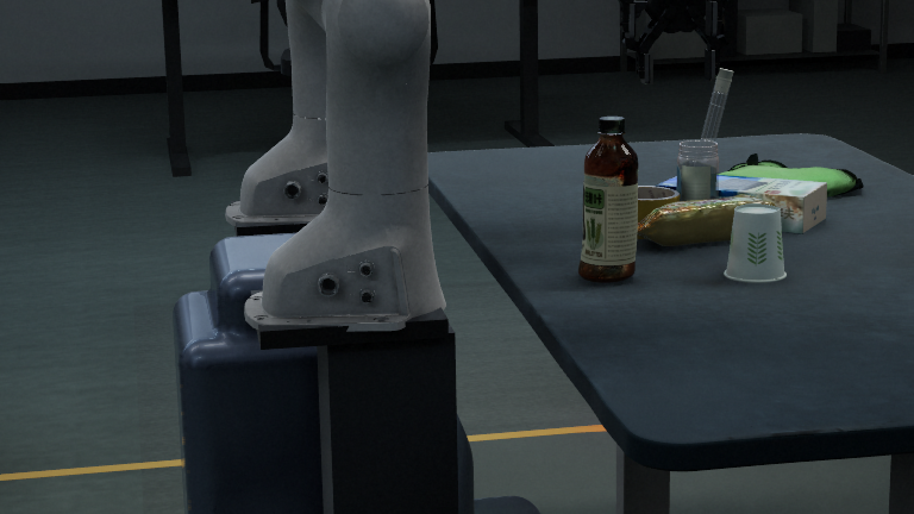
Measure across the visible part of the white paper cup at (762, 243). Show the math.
True size ≈ 6.0 cm
Opposite edges: (730, 243), (781, 243)
Apparent size = 781 - 730 = 51 px
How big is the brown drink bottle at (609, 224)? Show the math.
True size ≈ 17.8 cm
Opposite edges: (606, 283), (614, 133)
Apparent size = √((614 - 606)² + (283 - 133)²) = 150 px
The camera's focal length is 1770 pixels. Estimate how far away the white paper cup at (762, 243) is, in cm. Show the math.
Depth = focal length × true size / apparent size = 1770 × 6.0 / 51 = 208.2 cm
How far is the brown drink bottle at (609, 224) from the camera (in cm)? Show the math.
Depth = focal length × true size / apparent size = 1770 × 17.8 / 150 = 210.0 cm
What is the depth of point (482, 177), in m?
2.736
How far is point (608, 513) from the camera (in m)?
3.353
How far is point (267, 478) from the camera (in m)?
2.103
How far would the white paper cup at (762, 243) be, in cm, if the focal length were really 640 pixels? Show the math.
Depth = focal length × true size / apparent size = 640 × 6.0 / 51 = 75.3 cm
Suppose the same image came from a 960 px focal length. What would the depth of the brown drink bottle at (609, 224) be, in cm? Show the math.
Depth = focal length × true size / apparent size = 960 × 17.8 / 150 = 113.9 cm
